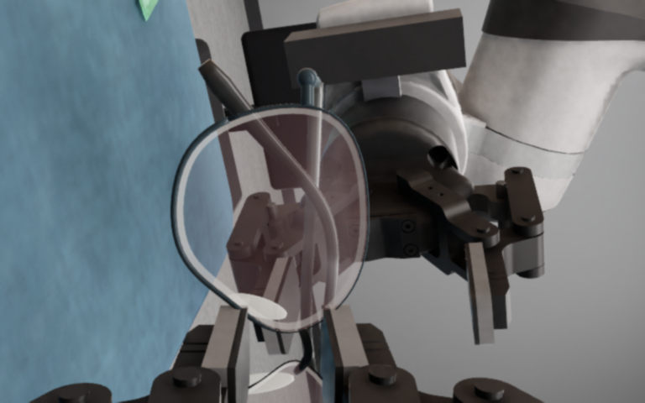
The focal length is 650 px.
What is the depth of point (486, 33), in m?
0.424
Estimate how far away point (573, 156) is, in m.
0.427
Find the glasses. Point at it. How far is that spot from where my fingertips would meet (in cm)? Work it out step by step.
Where the fingertips would meet: pixel (285, 353), depth: about 15.6 cm
Glasses: pixel (301, 175), depth: about 14.8 cm
Ahead = object depth - fingertip depth = 14.8 - 15.6 = -0.8 cm
Right of the fingertips: about 0.4 cm
Down from the fingertips: about -4.2 cm
Distance = sqrt(ahead^2 + right^2 + down^2) = sqrt((-0.8)^2 + 0.4^2 + (-4.2)^2) = 4.3 cm
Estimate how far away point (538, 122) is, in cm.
40.9
